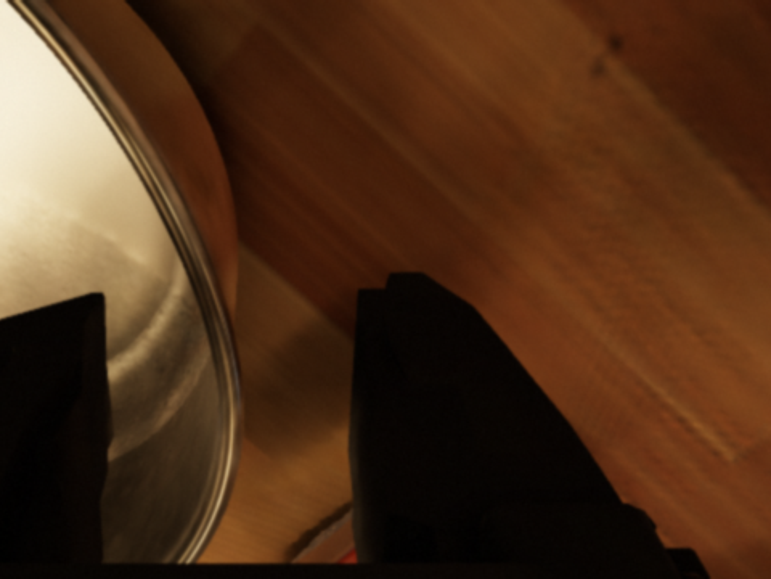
Prompt: Tell me whether the jaws would still fall short of point (585,349) once pushed 2 cm along their axis.
Response: yes

Prompt: am I lined up on point (609,307) to within 4 cm
Response: no

Prompt: how far is point (609,307) in front of gripper along the direction its pointing
I need it in centimeters.
Response: 3.5

Prompt: Tell me whether point (585,349) sits left of the fingers.
Response: no

